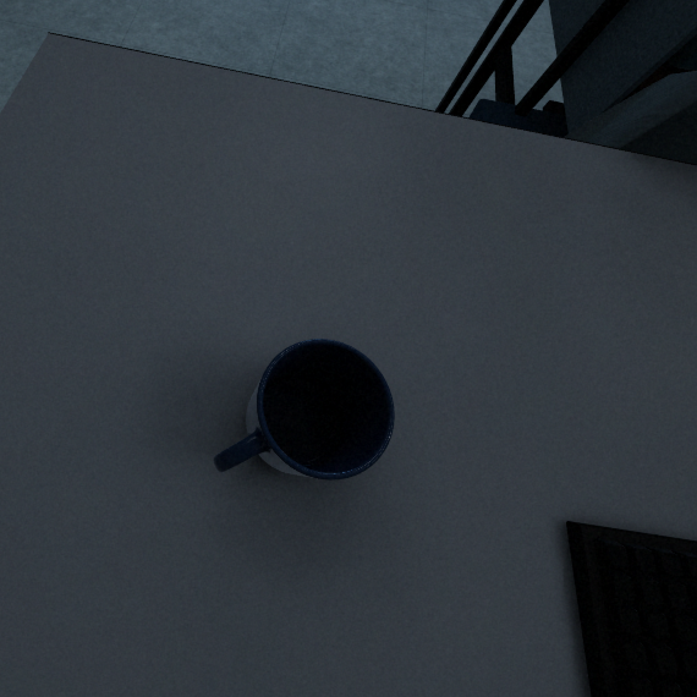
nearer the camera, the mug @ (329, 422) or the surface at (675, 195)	mug @ (329, 422)
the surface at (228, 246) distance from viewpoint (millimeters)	327
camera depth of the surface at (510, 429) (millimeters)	372
